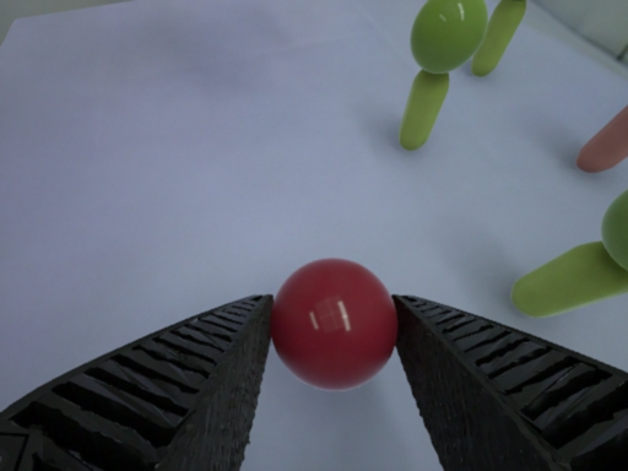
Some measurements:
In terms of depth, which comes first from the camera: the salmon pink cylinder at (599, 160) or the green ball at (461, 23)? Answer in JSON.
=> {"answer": "green ball"}
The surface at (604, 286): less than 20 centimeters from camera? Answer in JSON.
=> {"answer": true}
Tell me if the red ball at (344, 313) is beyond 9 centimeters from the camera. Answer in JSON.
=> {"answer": false}
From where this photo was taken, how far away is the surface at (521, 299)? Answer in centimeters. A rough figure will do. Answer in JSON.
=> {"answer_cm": 12}
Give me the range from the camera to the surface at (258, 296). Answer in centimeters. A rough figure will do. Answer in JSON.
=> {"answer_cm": 7}
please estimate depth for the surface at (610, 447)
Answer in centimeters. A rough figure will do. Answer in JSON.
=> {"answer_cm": 3}
